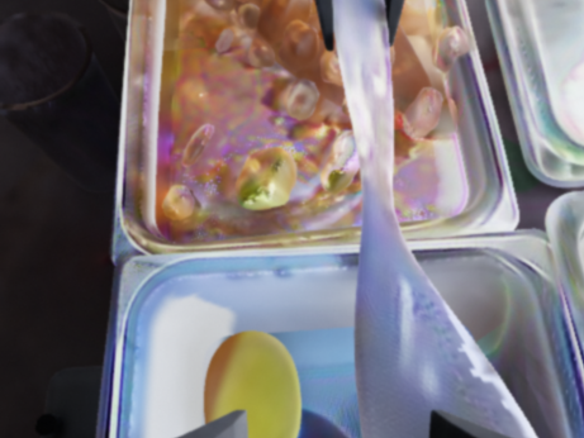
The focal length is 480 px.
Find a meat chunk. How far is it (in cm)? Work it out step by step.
Location: (297, 38)
Endpoints: (283, 61), (313, 27)
Apparent size = √((313 − 283)² + (61 − 27)²) = 45 px
True size ≈ 3.3 cm
Depth = focal length × true size / apparent size = 480 × 3.3 / 45 = 35.2 cm
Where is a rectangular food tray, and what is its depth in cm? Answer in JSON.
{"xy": [509, 65], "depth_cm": 33.8}
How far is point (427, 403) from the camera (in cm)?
17.2
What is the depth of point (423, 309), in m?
0.185
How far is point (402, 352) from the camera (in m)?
0.180
